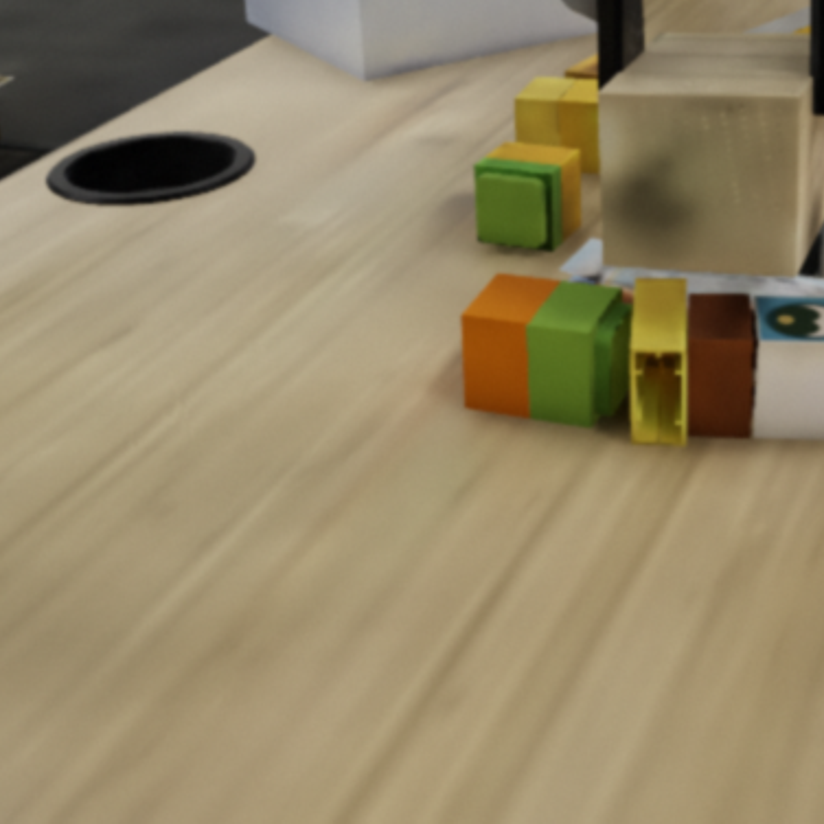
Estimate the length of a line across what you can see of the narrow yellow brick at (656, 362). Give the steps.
Actual size ≈ 1.5 cm
Edges: (631, 362), (685, 362)
Apparent size = 685 - 631 = 54 px
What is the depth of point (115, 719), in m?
0.365
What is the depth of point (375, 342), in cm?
53.7
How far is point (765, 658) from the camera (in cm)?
36.9
